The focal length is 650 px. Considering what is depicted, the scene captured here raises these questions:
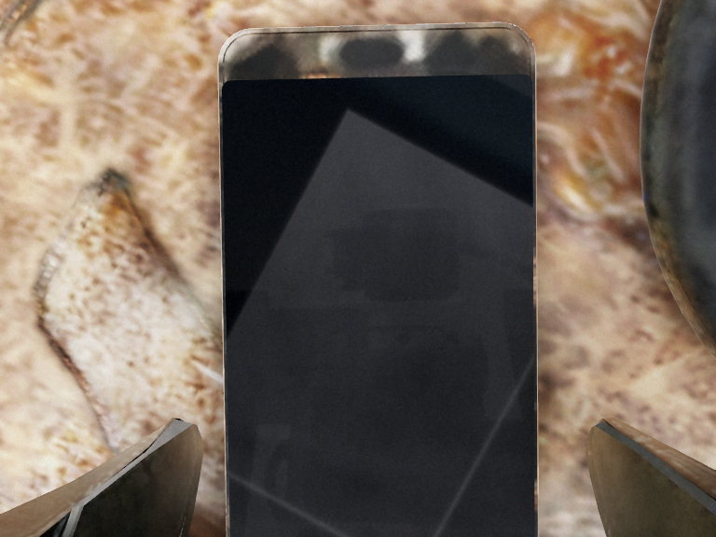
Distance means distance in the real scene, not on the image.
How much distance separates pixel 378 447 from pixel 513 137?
75 millimetres

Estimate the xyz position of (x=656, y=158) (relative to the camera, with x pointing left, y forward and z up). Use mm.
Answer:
(-57, 125, 21)

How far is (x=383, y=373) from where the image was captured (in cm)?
14.7

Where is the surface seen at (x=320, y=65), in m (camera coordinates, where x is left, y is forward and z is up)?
(0.008, 0.146, 0.045)

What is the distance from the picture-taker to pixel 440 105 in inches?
5.71

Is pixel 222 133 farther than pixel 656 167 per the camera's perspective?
Yes

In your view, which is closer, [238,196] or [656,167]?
[656,167]

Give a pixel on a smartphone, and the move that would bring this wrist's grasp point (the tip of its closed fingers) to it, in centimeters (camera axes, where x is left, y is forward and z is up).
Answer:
(332, 199), offset (1.2, 0.6, 4.7)

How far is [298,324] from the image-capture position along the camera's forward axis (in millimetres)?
147

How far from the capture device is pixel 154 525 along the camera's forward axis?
119 millimetres

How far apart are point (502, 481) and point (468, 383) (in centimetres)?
2.3

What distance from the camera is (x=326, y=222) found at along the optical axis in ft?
0.481

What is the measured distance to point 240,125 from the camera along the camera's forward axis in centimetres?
14.7

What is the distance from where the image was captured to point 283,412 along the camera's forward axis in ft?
0.486

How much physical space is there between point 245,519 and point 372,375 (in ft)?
0.144

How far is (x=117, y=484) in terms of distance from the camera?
10.2 cm
